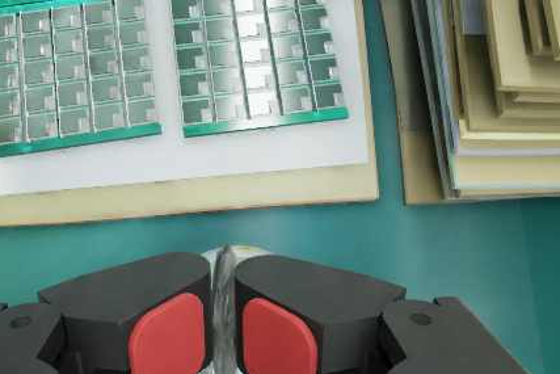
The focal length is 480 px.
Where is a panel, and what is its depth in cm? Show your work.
Position in the image: (328, 108)
Opposite edges: (176, 69), (334, 51)
Size in the image = √((334 − 176)² + (69 − 51)²) = 159 px
Actual size ≈ 10.2 cm
Depth = focal length × actual size / size in the image = 480 × 10.2 / 159 = 30.8 cm
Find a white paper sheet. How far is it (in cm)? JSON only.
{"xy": [194, 152], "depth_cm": 29.9}
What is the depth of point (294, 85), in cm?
30.5
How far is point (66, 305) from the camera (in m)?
0.149
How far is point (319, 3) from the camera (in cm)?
31.9
